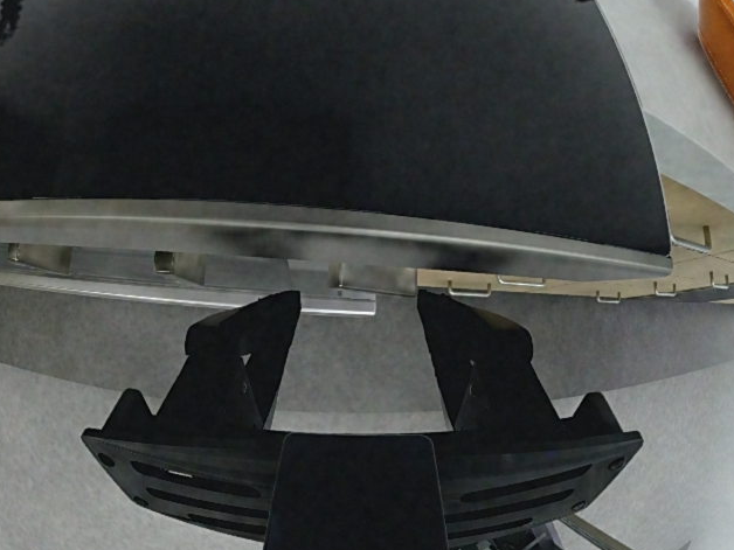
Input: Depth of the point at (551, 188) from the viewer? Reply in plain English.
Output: Around 2.7 inches.
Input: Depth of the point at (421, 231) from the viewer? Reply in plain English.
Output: Around 2.5 inches.
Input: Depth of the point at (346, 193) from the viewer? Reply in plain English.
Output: Around 2.4 inches.
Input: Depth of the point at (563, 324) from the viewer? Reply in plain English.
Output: Around 39.7 inches.
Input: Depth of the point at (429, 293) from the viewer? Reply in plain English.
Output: Around 6.4 inches.
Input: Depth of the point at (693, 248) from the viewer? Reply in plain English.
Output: Around 9.2 inches.
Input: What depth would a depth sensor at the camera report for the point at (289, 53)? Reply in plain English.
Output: About 2.5 inches.
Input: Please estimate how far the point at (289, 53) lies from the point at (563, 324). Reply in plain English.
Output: My estimate is 45.9 inches.
